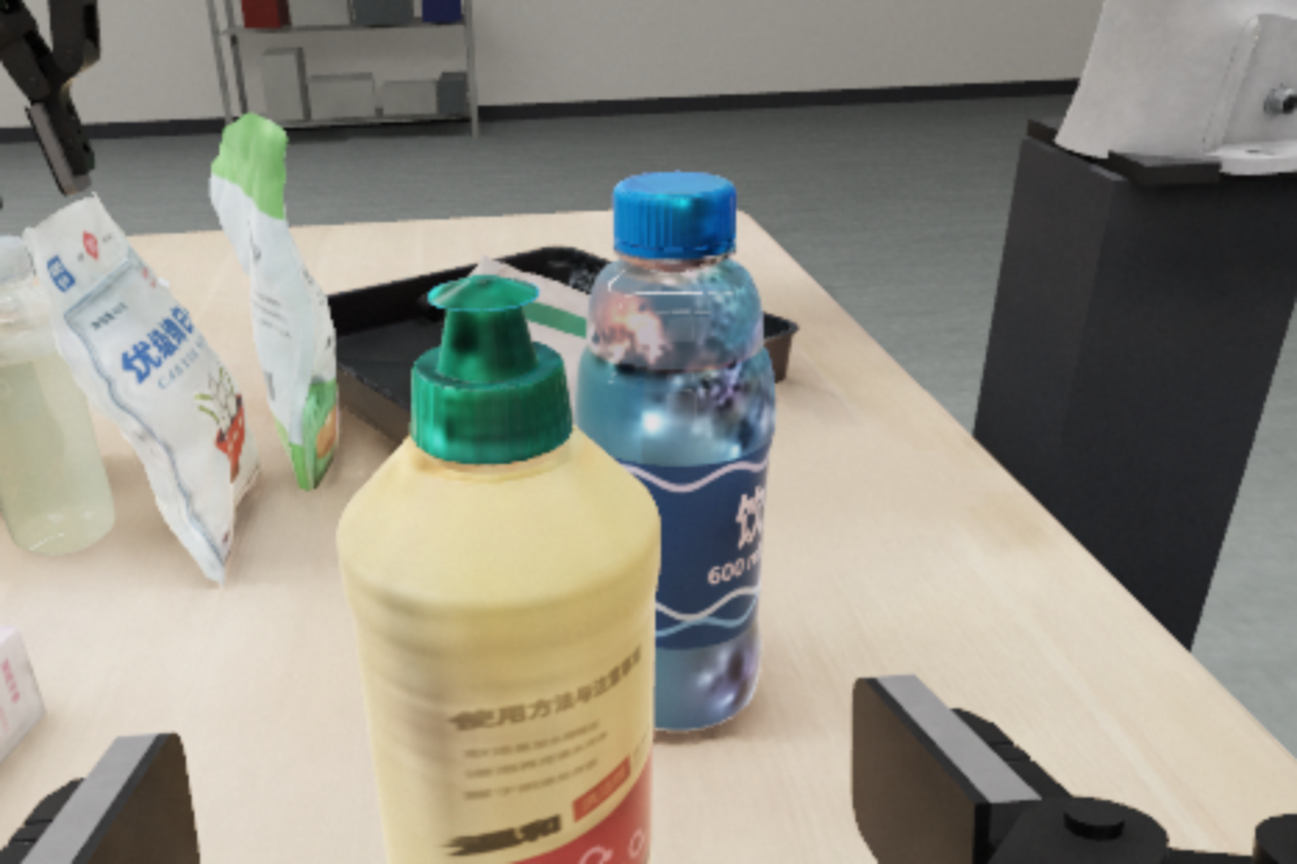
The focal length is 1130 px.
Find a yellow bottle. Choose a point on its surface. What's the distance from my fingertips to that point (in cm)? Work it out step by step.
Where the fingertips would meet: at (524, 753), depth ≈ 15.2 cm
Yellow bottle: at (517, 623), depth ≈ 18.9 cm
Forward = object depth − fingertip depth = 18.9 − 15.2 = 3.7 cm
Right of the fingertips ≈ -0.2 cm
Down from the fingertips ≈ -1.4 cm
Distance = √(forward² + right² + down²) = √(3.7² + (-0.2)² + (-1.4)²) = 4.0 cm
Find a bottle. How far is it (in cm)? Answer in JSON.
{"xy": [15, 362], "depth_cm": 52.9}
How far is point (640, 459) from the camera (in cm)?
38.5
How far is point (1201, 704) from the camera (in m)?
0.454
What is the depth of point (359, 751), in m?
0.445
